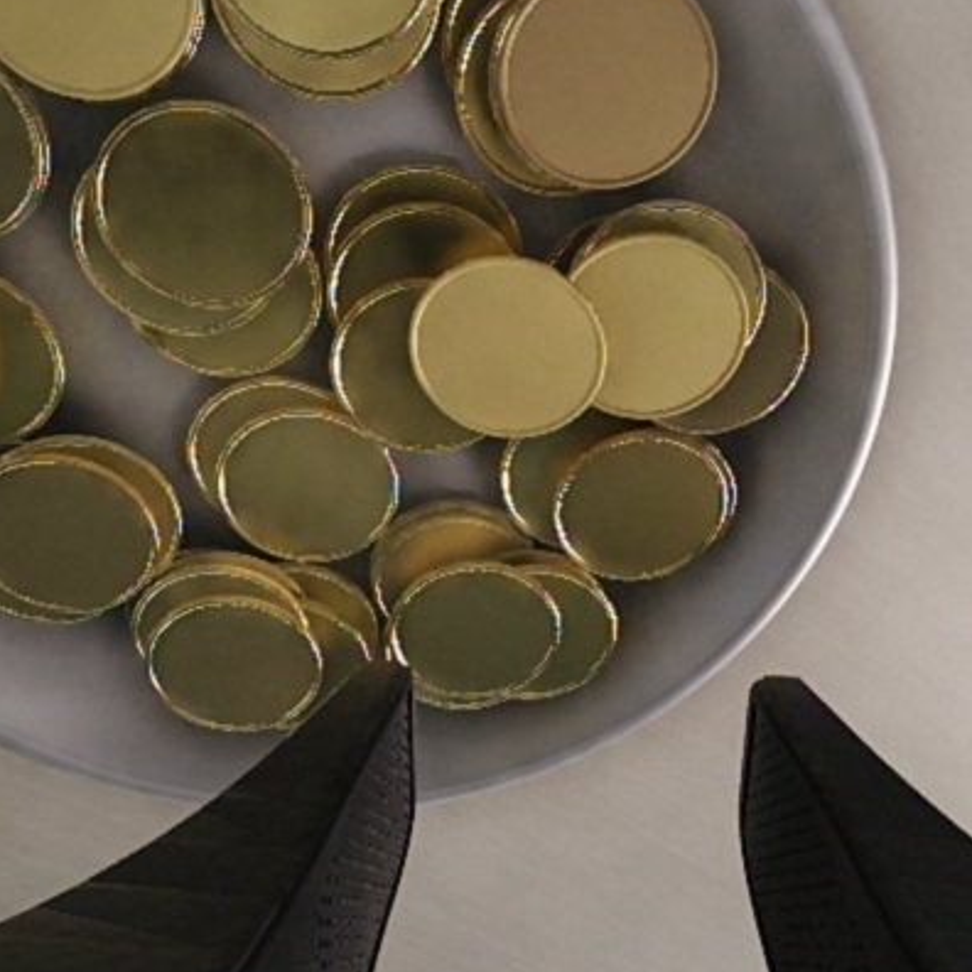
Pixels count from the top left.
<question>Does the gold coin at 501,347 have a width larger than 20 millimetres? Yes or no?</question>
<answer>yes</answer>
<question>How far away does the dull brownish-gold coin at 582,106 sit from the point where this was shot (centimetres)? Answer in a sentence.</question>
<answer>The dull brownish-gold coin at 582,106 appears at a camera distance of 15.2 centimetres.</answer>
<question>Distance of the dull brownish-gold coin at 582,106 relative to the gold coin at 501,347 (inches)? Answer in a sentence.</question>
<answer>The dull brownish-gold coin at 582,106 lies at a distance from the gold coin at 501,347 of about 1.6 inches.</answer>
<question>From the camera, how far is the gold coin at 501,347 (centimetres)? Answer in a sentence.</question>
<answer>Along the camera's viewing axis, the gold coin at 501,347 is 16.6 centimetres out.</answer>
